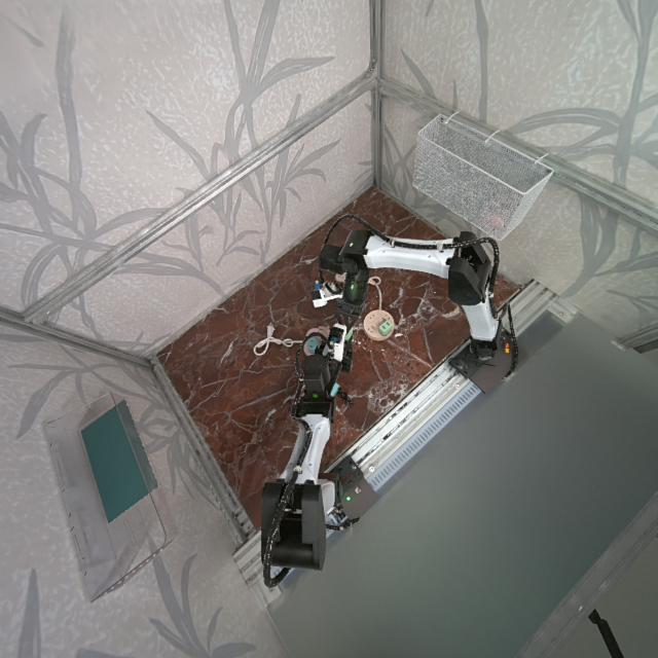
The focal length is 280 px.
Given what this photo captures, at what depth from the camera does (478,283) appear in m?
0.56

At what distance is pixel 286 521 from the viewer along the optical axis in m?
0.45

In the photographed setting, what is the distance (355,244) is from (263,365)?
554 millimetres

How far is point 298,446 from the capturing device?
1.740 feet

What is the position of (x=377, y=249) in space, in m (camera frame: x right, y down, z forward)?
(0.102, -0.167, 0.596)

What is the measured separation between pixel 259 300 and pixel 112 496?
0.70 m

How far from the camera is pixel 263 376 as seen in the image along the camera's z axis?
968 millimetres

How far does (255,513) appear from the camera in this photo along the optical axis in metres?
0.82

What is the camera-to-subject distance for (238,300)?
1.09 metres

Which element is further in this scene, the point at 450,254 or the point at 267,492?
the point at 450,254

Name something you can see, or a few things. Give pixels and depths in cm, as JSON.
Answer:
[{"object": "white mesh basket", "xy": [516, 218], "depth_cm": 74.1}, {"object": "clear bin", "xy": [118, 561], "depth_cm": 51.3}, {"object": "beige round power strip", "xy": [369, 328], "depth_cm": 94.2}]

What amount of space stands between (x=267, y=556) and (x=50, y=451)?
0.49m

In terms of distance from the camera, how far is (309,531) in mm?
420

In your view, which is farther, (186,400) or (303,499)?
(186,400)

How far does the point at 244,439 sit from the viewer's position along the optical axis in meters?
0.90

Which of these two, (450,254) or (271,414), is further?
(271,414)

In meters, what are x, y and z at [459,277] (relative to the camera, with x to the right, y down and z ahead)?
(0.240, -0.096, 0.525)

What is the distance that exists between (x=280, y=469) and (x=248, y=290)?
0.65 m
